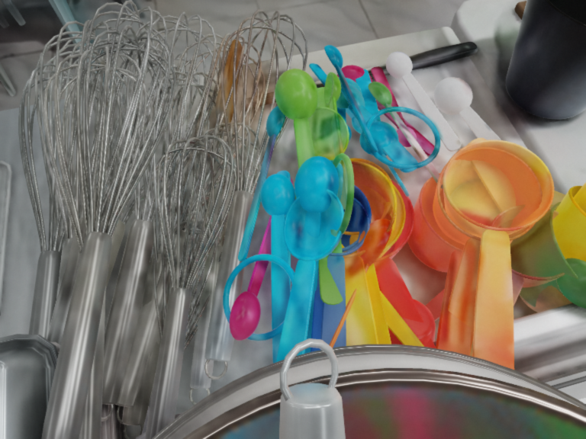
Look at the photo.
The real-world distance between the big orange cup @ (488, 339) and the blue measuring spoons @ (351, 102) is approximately 18 centimeters.
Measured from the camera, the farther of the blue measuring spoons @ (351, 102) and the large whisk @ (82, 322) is the blue measuring spoons.
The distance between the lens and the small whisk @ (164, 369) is 24 centimeters.
